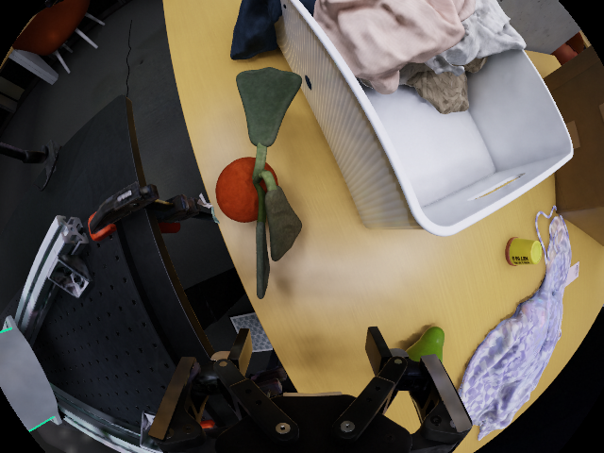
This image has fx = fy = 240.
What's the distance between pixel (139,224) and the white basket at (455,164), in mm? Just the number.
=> 427
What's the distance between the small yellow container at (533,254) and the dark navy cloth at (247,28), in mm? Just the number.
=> 533
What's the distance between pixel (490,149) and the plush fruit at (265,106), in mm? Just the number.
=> 362
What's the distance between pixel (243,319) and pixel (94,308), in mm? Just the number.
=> 800
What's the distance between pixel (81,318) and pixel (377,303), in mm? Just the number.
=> 398
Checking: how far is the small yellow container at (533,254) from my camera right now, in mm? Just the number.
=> 238
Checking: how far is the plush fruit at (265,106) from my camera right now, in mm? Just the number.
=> 193
